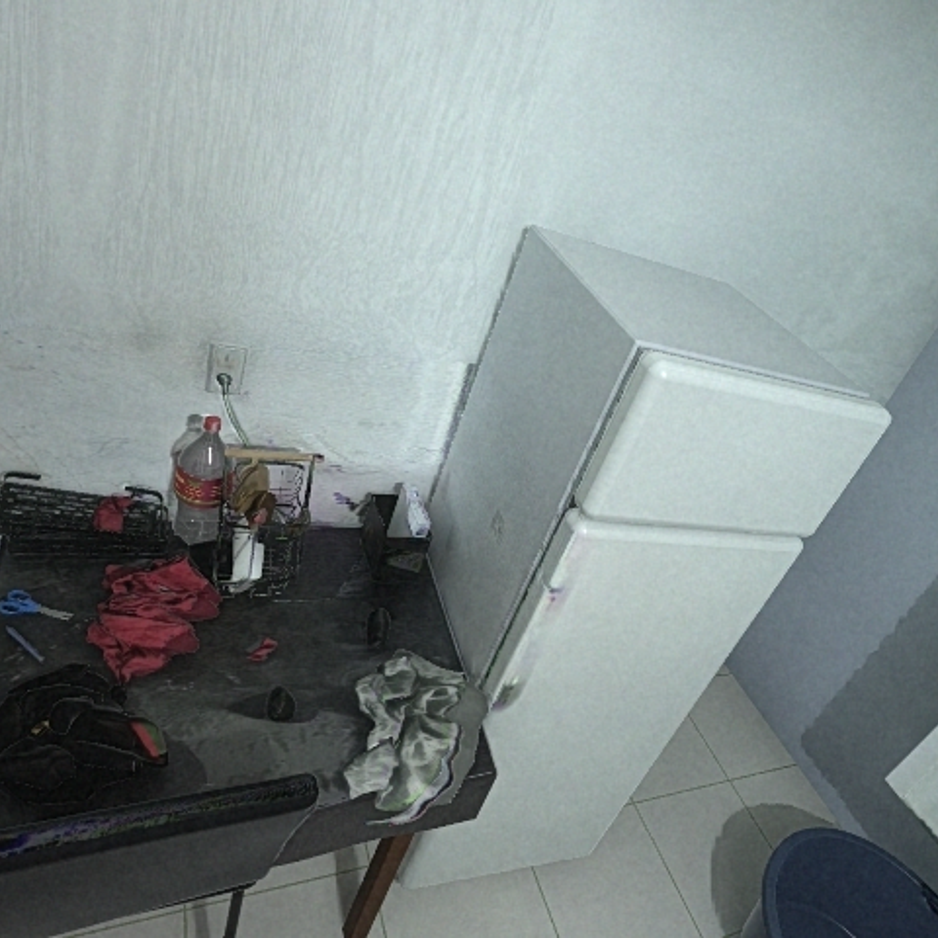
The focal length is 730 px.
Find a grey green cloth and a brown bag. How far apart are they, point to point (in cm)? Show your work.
Grey green cloth: at (430, 743), depth ≈ 142.9 cm
Brown bag: at (251, 497), depth ≈ 156.6 cm
Difference in the image plane ≈ 63.2 cm
Depth difference = 156.6 - 142.9 = 13.7 cm
Straight-line distance = √(difference in the image plane² + depth difference²) = √(63.2² + 13.7²) = 64.7 cm
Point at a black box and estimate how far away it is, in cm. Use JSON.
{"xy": [378, 550], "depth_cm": 182.0}
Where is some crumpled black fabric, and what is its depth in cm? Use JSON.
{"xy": [65, 724], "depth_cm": 118.2}
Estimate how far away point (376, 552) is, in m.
1.832
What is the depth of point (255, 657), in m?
1.518
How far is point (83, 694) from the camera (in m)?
1.283
